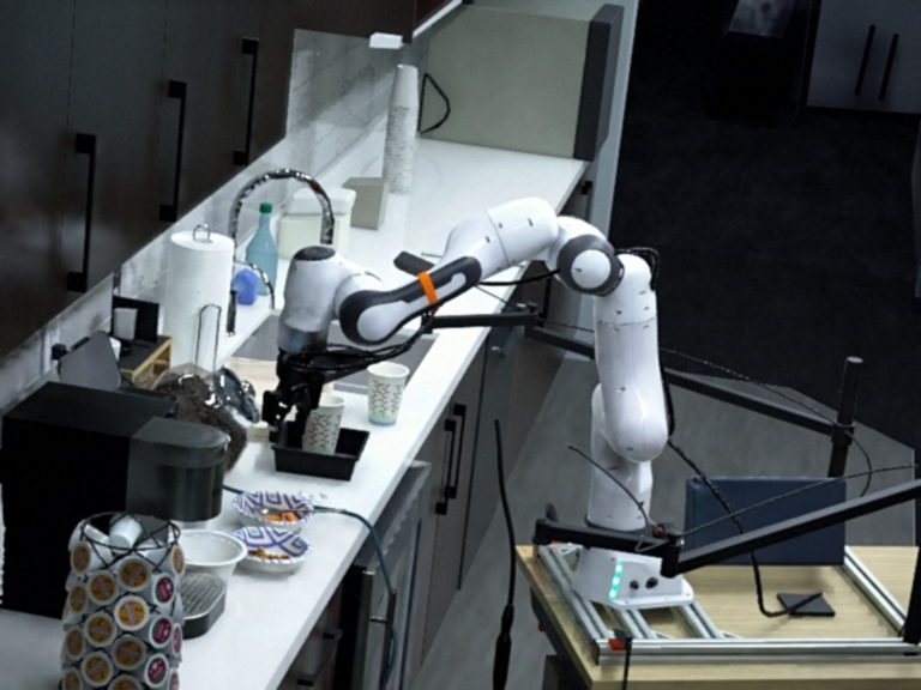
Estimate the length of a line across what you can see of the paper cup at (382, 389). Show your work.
Physical span ~ 13.5 cm
Endpoints: (374, 424), (389, 363)
Span in the image = sqrt((389 - 374)**2 + (424 - 363)**2) = 63 px
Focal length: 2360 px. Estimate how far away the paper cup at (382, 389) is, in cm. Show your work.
Distance from the camera = focal length * physical span / span in the image = 2360 * 13.5 / 63 = 505.7 cm
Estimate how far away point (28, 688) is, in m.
3.53
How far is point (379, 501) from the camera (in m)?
4.45
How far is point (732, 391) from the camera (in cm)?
473.4
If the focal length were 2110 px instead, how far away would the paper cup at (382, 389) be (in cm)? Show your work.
Distance from the camera = focal length * physical span / span in the image = 2110 * 13.5 / 63 = 452.1 cm
